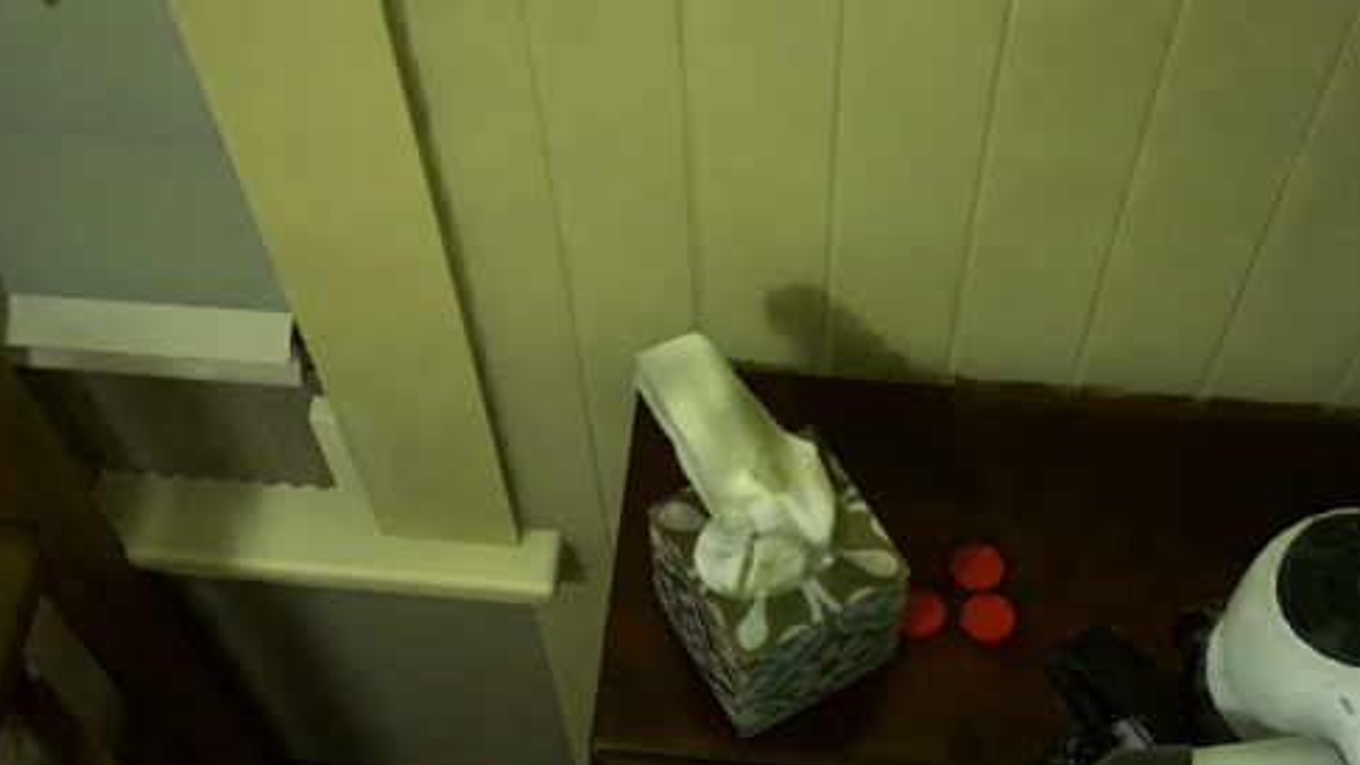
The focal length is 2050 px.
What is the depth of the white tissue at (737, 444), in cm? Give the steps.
Physical size ≈ 5.9 cm
Edge pixels: (687, 475), (775, 421)
Apparent size = √((775 − 687)² + (475 − 421)²) = 103 px
Depth = focal length × physical size / apparent size = 2050 × 5.9 / 103 = 117.4 cm
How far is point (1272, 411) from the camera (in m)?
1.320
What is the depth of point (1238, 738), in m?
0.916
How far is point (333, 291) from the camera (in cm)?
135.0
